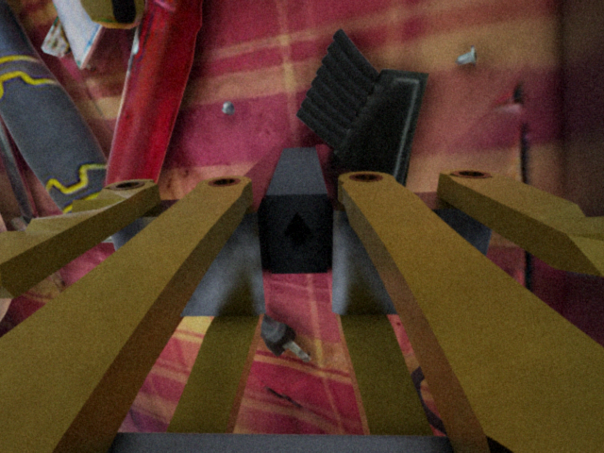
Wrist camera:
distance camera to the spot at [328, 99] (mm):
113
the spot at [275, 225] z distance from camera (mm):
69
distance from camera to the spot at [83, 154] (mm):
149
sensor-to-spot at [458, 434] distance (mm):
16
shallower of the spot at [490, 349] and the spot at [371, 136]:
spot at [490, 349]
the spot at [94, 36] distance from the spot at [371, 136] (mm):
129
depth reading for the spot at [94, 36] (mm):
130
